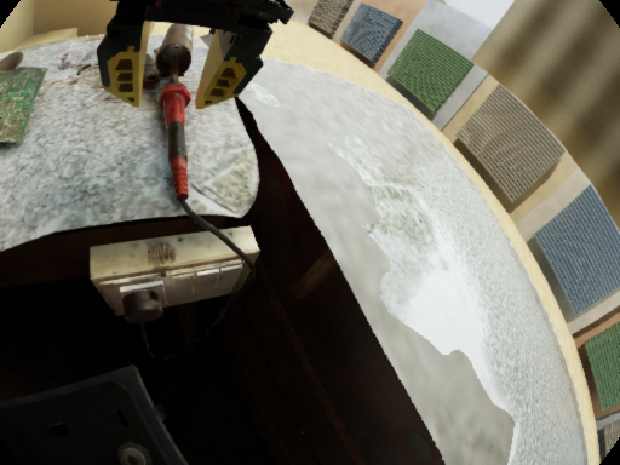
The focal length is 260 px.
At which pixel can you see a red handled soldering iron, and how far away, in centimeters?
(172,104), 17.7 centimeters

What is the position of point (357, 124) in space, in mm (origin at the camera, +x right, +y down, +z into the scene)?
(79, -179, 393)

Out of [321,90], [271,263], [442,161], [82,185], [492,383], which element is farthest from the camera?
[442,161]

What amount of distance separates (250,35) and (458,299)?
31.1cm

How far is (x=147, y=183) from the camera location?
0.499ft

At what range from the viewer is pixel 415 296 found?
230 mm

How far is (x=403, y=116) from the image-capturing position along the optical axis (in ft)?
1.87

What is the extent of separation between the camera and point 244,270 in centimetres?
21.8

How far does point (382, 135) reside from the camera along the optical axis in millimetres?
415

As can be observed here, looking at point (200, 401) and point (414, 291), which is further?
point (200, 401)

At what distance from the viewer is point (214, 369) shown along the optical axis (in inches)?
28.35

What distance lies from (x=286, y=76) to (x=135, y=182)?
1.141 feet

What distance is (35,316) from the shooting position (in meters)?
0.48

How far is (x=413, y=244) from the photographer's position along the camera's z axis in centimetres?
27.0

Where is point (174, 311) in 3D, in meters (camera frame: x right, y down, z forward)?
(-0.467, 0.274, 0.772)

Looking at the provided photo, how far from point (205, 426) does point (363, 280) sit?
0.78m

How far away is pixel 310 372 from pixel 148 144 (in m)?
0.33
